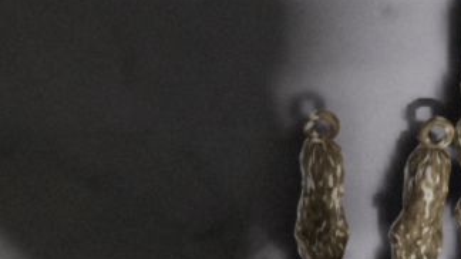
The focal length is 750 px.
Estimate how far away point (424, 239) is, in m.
0.158
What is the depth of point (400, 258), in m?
0.161
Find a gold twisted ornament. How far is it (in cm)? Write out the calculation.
Pixel: (327, 249)
Endpoints: (297, 245), (346, 245)
Size in the image = 346 − 297 = 49 px
Physical size ≈ 1.1 cm
Distance = focal length × physical size ÷ size in the image = 750 × 1.1 ÷ 49 = 16.8 cm
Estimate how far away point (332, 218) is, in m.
0.155
